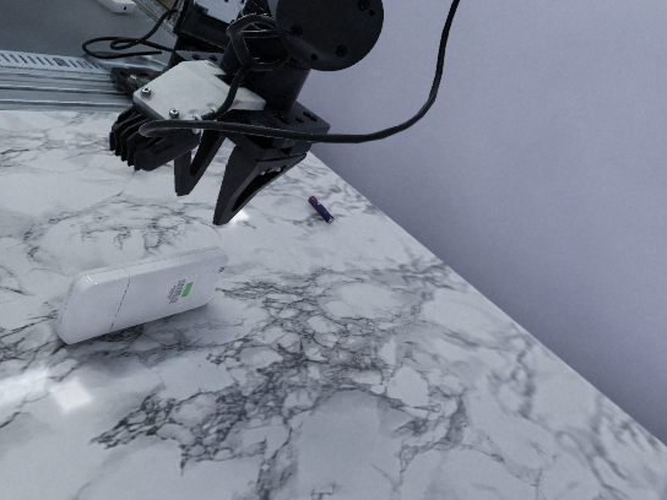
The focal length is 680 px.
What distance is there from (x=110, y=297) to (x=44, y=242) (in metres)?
0.118

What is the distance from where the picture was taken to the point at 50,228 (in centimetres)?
55.5

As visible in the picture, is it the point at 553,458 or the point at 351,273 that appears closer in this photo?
the point at 553,458

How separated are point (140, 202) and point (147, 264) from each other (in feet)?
0.602

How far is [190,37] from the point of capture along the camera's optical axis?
0.849 m

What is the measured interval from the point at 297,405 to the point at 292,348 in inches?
2.56

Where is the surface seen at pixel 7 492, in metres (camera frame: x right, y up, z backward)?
(-0.174, -0.129, -0.361)

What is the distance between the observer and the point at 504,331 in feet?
2.592

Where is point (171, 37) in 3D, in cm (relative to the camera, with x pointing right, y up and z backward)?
(-26.2, 34.2, -108.7)

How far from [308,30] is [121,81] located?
541 mm

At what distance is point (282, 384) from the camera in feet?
1.752

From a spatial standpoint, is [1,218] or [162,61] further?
[162,61]

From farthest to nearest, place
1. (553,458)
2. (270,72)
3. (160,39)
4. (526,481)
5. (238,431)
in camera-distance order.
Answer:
1. (160,39)
2. (553,458)
3. (526,481)
4. (238,431)
5. (270,72)

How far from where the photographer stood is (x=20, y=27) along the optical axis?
849 mm

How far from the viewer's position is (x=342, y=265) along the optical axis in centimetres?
73.7

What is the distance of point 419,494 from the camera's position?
19.94 inches

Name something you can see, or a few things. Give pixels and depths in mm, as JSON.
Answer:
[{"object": "white remote control", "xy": [199, 280], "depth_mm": 530}]

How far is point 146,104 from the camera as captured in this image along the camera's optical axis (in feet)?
1.279
